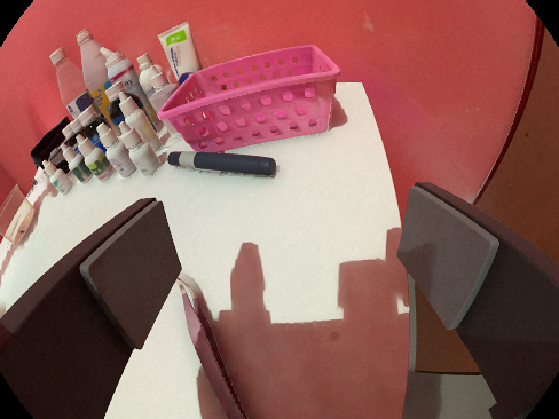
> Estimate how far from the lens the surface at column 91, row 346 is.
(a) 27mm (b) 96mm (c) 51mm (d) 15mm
(a) 27mm
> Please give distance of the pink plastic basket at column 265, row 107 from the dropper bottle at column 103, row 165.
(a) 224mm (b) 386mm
(a) 224mm
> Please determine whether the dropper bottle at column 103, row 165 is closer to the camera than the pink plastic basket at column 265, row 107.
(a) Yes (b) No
(b) No
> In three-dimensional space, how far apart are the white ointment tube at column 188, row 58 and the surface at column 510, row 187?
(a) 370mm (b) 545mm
(b) 545mm
